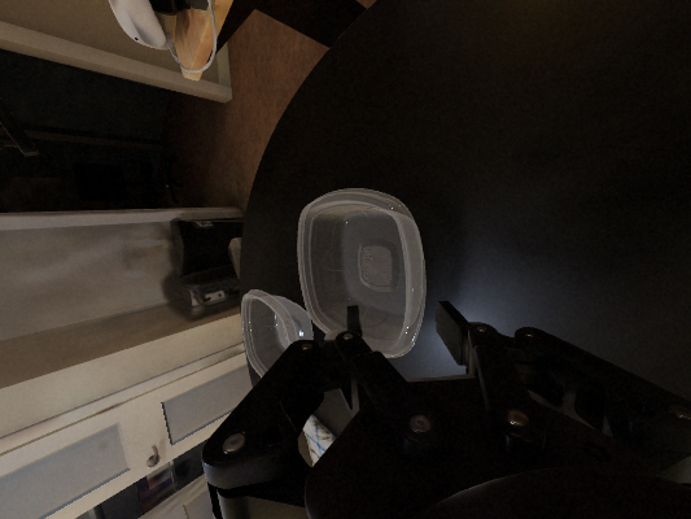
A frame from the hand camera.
What distance is there between pixel (573, 131) and the black box seen at (209, 243) in millimetres? Number only.
=> 2037
Distance between pixel (660, 142) and pixel (126, 400) please
In millimetres, please. Number only.
=> 2131
Which of the black box seen at (209, 243) and pixel (425, 358) is the camera farther from?
=> black box seen at (209, 243)
How far is pixel (471, 317) from me, looking through this camera in millimetres? Number only.
=> 251
If I'm looking through this camera, how far away is pixel (126, 400) in millimetres? Number only.
=> 1526
Distance of pixel (573, 131) from the lens in millimetres? Number only.
=> 175
depth check: pixel (660, 142) vs pixel (331, 428), which is farther
=> pixel (331, 428)
In three-dimensional space, how far apart are pixel (425, 358) and pixel (600, 229) in millimetres? Number only.
=> 202
